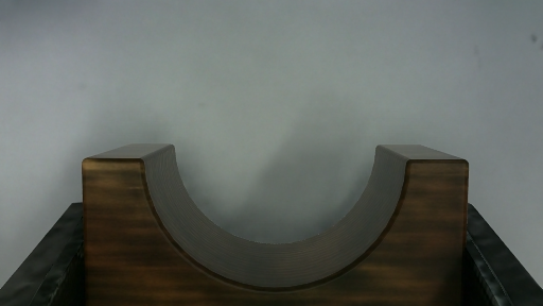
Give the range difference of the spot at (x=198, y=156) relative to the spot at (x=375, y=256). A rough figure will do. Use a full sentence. The depth of the spot at (x=198, y=156) exceeds that of the spot at (x=375, y=256) by 6 cm.
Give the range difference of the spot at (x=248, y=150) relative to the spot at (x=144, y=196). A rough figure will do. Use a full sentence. The depth of the spot at (x=248, y=150) exceeds that of the spot at (x=144, y=196) by 6 cm.
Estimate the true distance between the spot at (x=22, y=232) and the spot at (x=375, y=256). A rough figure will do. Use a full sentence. From the spot at (x=22, y=232) to the spot at (x=375, y=256) it is 10 cm.
